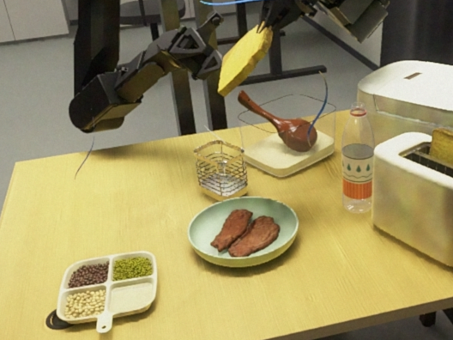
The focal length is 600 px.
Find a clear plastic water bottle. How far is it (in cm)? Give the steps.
Location: (352, 153)
Edges: (358, 102), (358, 212)
Size in the image = 212 - 102 = 110 px
Physical size ≈ 21.9 cm
Depth = focal length * physical size / size in the image = 600 * 21.9 / 110 = 119.5 cm
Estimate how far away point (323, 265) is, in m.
1.055
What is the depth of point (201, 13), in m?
1.599
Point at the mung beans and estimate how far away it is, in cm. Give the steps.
Location: (132, 270)
Edges: (113, 270), (151, 264)
Size in the image = sqrt((151 - 113)^2 + (270 - 264)^2) = 38 px
Physical size ≈ 6.7 cm
Depth = focal length * physical size / size in the image = 600 * 6.7 / 38 = 105.8 cm
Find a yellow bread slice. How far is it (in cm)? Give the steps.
Location: (233, 72)
Edges: (218, 83), (271, 30)
Size in the image = sqrt((271 - 218)^2 + (83 - 30)^2) = 75 px
Physical size ≈ 13.3 cm
Depth = focal length * physical size / size in the image = 600 * 13.3 / 75 = 106.4 cm
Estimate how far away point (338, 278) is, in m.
1.022
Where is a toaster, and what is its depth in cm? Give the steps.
Location: (438, 197)
Edges: (417, 251), (449, 164)
Size in the image = sqrt((449 - 417)^2 + (251 - 164)^2) = 93 px
Physical size ≈ 16.4 cm
Depth = focal length * physical size / size in the image = 600 * 16.4 / 93 = 105.8 cm
